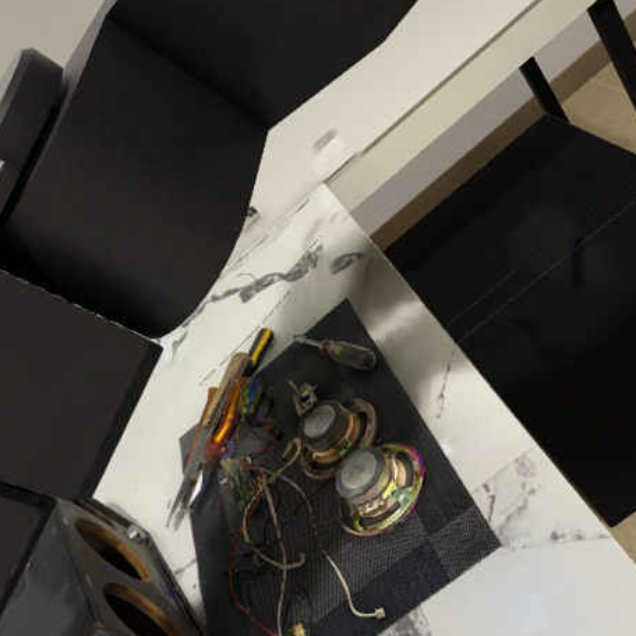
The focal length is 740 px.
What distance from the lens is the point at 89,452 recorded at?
31.0 centimetres

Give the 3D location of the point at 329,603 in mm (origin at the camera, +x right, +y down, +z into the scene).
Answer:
(10, 230, 585)

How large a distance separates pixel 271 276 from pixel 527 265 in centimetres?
54.3

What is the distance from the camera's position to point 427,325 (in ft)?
2.429

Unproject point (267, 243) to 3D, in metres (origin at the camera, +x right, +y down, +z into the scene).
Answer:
(-0.076, -0.110, 1.111)

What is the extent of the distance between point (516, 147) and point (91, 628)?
4.570ft

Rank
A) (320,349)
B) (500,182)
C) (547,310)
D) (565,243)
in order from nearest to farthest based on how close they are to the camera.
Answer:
(320,349) → (547,310) → (565,243) → (500,182)

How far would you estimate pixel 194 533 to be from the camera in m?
0.758

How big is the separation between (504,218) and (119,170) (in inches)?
50.11

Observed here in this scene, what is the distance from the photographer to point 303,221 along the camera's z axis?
3.545 feet

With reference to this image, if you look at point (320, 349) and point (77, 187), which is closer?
point (77, 187)

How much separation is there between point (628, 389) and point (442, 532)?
2.421 feet

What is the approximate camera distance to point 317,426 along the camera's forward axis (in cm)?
68.7

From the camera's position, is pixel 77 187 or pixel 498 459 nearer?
pixel 77 187

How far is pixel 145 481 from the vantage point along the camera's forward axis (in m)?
0.888

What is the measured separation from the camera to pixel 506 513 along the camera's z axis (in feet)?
1.760

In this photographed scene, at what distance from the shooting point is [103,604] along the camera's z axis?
0.552 m
